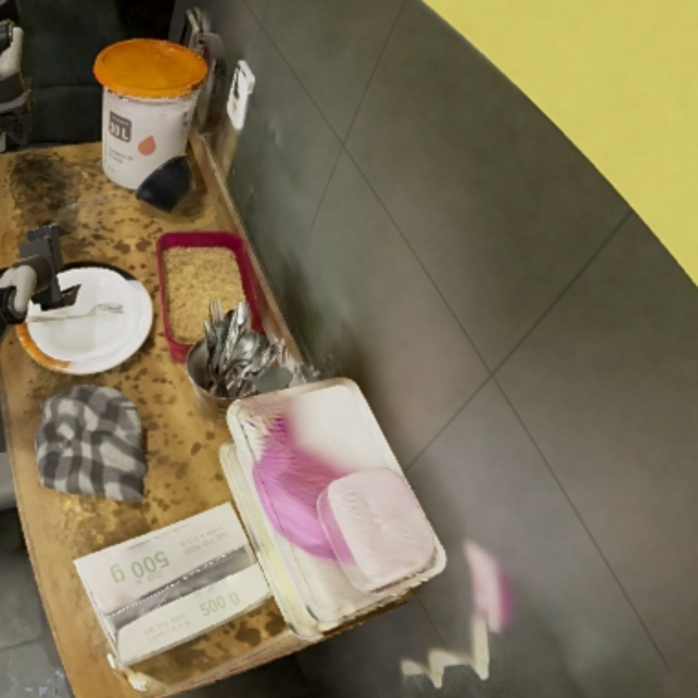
How much distance lies between the container at pixel [279, 446] and the spot at [248, 383], point to point, in centimeters?
About 26.5 centimetres
Next: the bucket at pixel [169, 61] or the container at pixel [279, 446], which is closer to the camera?
The container
Please report how much more distance separates the camera from the pink block at pixel [350, 519] than from the spot at [479, 21]. Answer in centimeters.
About 13.4 centimetres
Work out how far the magenta tub at pixel [187, 242] is from the camera's viewpoint. Answer in centimeters.
About 112.6 centimetres
Would the grey checked cloth at pixel [101, 436] be farther from the viewpoint than the spot at [242, 242]?
No
How far into the scene is the white cardboard box at pixel [195, 579], counting from the camera, in centimeters?
About 74.7 centimetres
Would you say the spot at [524, 57] is behind the spot at [35, 222], depth-wise, from the camera's view?
No
